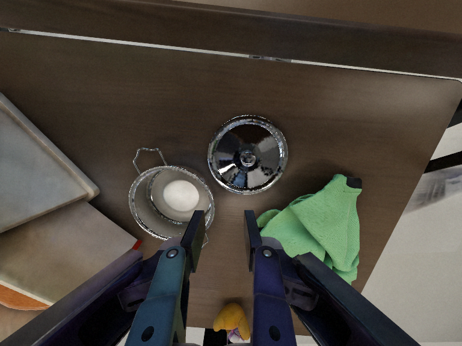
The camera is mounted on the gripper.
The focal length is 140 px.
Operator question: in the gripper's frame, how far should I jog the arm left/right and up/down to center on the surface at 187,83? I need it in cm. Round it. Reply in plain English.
The alignment correction needed for the surface at 187,83 in the gripper's frame is 4 centimeters left and 12 centimeters up.
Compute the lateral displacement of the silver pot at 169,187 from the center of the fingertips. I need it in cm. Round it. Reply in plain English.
Seen from the wrist camera, the silver pot is offset from the fingertips by 8 centimeters left.
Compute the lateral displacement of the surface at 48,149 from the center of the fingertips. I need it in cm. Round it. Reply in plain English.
Seen from the wrist camera, the surface at 48,149 is offset from the fingertips by 21 centimeters left.
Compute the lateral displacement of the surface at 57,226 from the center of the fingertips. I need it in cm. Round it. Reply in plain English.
Seen from the wrist camera, the surface at 57,226 is offset from the fingertips by 18 centimeters left.
